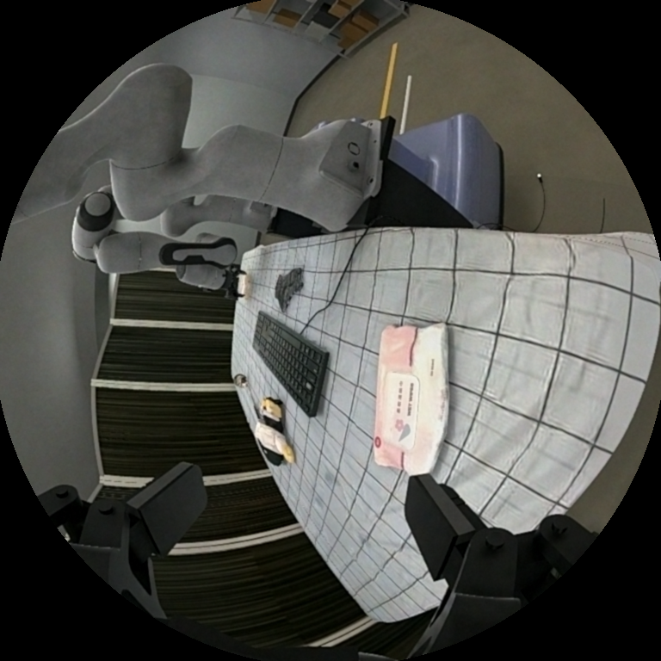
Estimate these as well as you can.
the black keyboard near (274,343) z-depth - 569 mm
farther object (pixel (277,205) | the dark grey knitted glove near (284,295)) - The dark grey knitted glove near (284,295)
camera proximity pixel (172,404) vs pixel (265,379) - Pixel (265,379)
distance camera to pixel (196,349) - 1428 mm
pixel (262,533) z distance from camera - 661 mm
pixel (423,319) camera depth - 236 mm
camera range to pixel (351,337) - 342 mm
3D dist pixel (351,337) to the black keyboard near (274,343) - 284 mm
